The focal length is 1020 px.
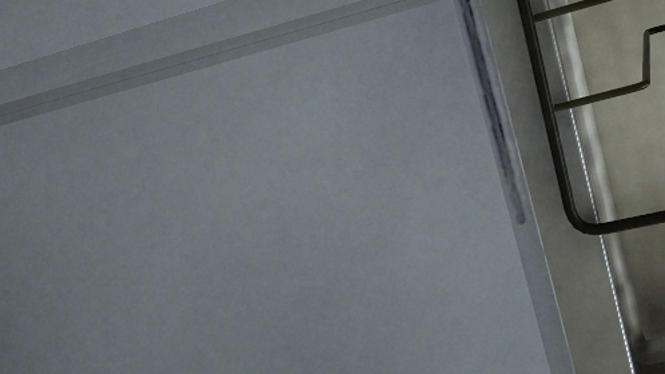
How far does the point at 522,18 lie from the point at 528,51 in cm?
1.0

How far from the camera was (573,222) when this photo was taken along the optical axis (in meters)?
0.306

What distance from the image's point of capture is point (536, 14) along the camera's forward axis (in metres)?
0.290

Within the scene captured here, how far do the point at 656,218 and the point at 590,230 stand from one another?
0.020 metres

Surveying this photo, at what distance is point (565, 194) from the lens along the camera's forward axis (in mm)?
303

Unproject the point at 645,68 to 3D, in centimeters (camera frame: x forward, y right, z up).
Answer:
(30.5, 9.6, 3.6)

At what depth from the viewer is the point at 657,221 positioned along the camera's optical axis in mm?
302

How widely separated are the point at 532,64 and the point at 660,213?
0.060 metres

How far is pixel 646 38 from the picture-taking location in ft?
1.140

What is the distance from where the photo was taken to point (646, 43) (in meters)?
0.339

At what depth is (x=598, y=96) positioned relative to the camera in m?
0.293

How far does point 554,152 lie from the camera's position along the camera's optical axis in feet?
0.984

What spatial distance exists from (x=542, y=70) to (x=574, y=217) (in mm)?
46

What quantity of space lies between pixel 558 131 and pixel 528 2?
0.040 meters

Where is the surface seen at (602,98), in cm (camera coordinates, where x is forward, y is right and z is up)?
(29.3, 7.9, 2.6)

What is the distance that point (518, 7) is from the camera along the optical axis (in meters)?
0.289

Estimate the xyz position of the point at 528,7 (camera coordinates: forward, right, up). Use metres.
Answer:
(0.288, 0.056, 0.051)
